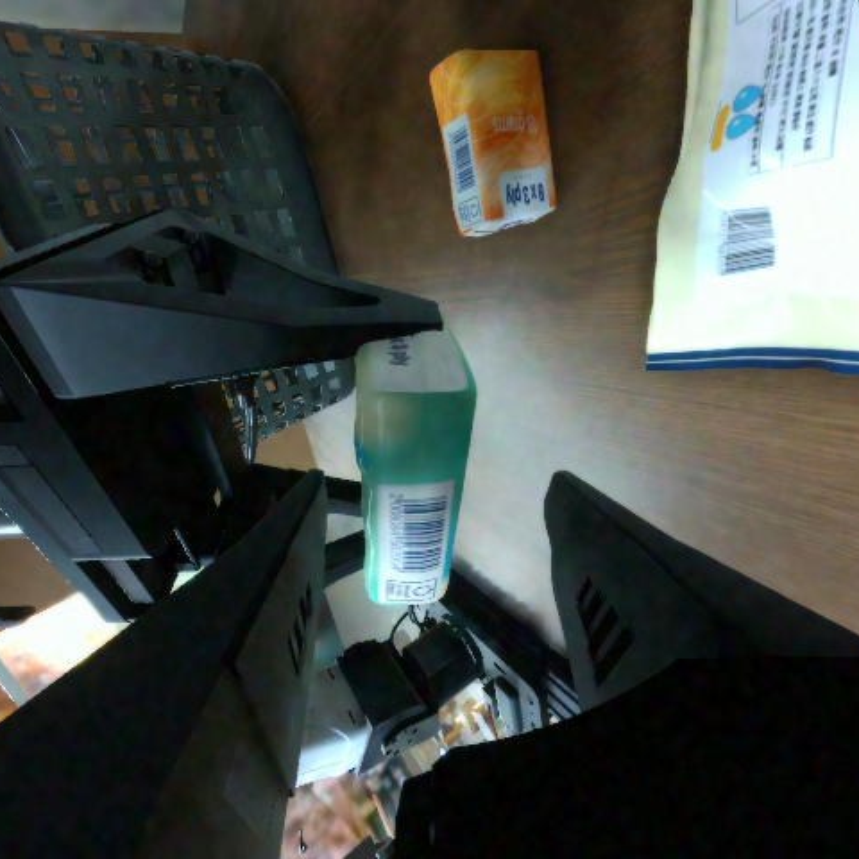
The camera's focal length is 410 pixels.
The estimated depth of the grey plastic basket @ x=15, y=188 from the camera is twenty-nine centimetres.
Measured from the camera, the green tissue pack @ x=437, y=410 is eight centimetres away.
The distance between the lens and the orange tissue pack @ x=509, y=190 is twenty centimetres.
The real-world width of the orange tissue pack @ x=509, y=190 is close to five centimetres.
